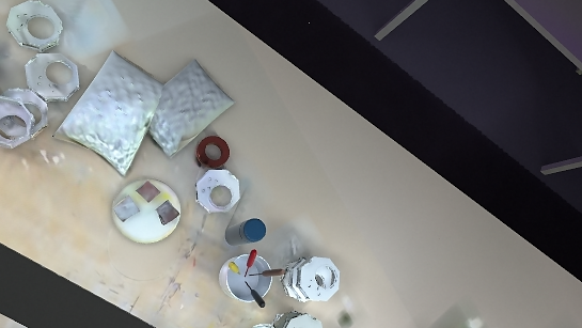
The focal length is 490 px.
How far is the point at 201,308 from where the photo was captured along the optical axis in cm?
131.3

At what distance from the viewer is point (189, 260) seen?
1.33m

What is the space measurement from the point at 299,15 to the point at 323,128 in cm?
119.6

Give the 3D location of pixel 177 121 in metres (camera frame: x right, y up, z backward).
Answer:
(-0.307, 0.115, -1.352)

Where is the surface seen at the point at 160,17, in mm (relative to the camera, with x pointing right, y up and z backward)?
(-373, 420, -1445)

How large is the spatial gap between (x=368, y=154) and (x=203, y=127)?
0.55 m

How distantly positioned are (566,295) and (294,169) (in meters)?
1.18

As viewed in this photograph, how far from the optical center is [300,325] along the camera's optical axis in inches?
50.68

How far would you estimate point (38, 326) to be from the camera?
1.464 feet

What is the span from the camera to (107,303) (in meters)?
0.47

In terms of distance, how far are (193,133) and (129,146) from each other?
0.18 metres

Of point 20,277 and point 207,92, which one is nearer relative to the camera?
point 20,277

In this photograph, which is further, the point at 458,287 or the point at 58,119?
the point at 458,287

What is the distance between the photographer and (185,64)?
144.2cm

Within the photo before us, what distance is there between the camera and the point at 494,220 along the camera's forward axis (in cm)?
173.9

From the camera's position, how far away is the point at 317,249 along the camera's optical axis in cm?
146.9

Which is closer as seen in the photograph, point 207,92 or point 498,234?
point 207,92
